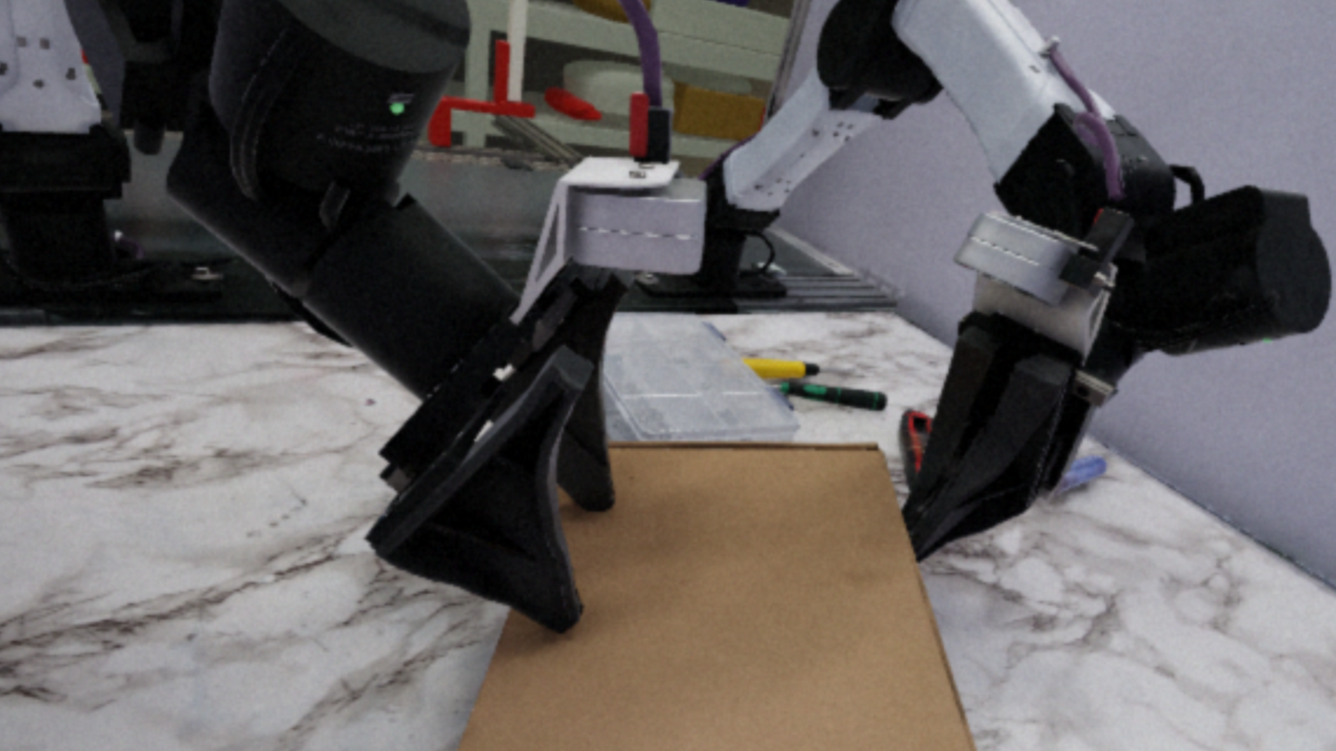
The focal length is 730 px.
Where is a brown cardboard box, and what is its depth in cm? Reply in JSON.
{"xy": [722, 644], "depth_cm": 29.7}
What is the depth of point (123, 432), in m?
0.451
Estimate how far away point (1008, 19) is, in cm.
46.5
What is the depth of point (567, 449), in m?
0.360
